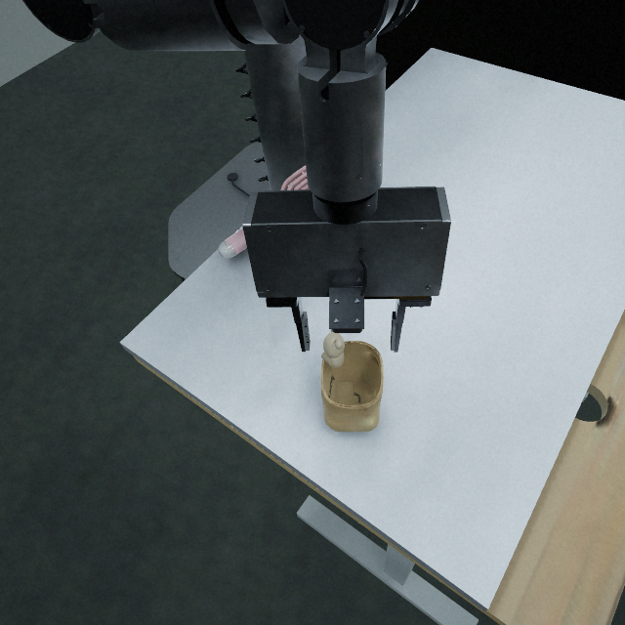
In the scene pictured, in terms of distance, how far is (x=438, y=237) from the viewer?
0.363 metres

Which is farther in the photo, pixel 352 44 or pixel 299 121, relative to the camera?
pixel 299 121

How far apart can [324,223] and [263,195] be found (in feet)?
0.196

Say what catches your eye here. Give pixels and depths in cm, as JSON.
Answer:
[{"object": "pink hairbrush", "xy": [239, 243], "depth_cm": 68.9}, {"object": "brown bag-shaped holder", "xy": [344, 374], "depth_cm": 57.6}]

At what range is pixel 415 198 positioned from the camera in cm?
37.3

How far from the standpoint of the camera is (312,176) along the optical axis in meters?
0.340

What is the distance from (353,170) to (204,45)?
0.434ft

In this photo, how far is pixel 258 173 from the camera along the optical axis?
131.4 centimetres

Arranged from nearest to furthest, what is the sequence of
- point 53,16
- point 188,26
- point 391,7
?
point 391,7 < point 188,26 < point 53,16

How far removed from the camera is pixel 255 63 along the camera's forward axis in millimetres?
832

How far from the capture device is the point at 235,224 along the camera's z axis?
1215 millimetres

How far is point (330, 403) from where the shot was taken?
0.499m

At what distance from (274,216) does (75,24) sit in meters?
0.226

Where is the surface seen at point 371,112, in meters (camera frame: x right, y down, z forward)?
(0.035, -0.117, 0.302)

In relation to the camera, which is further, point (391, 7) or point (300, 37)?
point (300, 37)

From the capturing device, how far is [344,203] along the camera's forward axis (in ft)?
1.190

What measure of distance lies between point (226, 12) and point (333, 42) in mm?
80

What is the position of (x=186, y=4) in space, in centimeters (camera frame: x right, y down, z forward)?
(-7.6, -18.6, 31.1)
